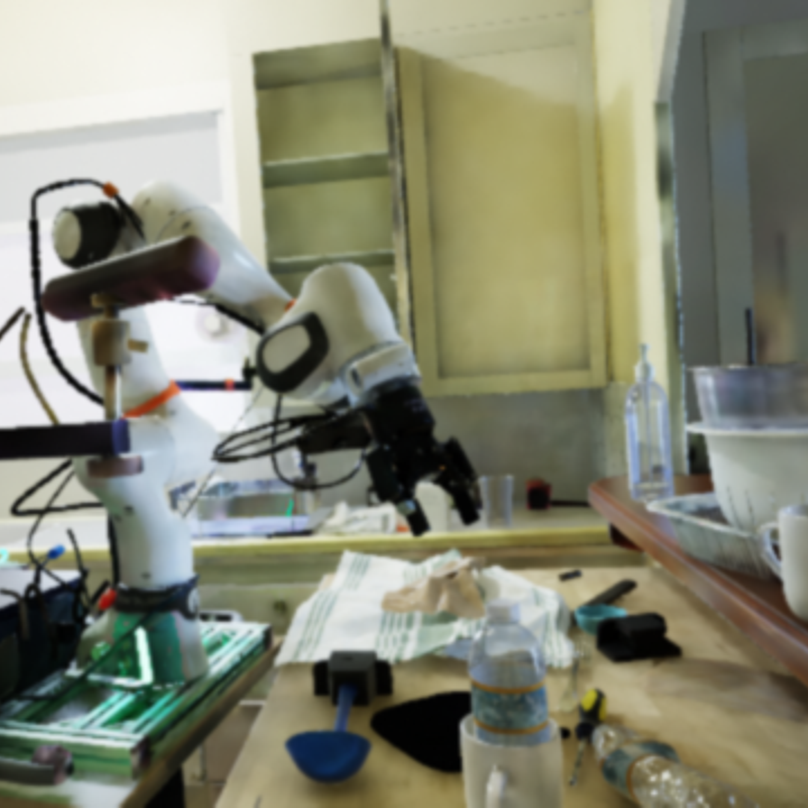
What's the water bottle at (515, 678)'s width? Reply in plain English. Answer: Close to 60 mm.
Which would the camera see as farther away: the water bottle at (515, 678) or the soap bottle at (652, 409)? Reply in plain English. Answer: The more distant is the soap bottle.
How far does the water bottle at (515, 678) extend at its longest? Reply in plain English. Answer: I make the water bottle at (515, 678) about 100 mm.
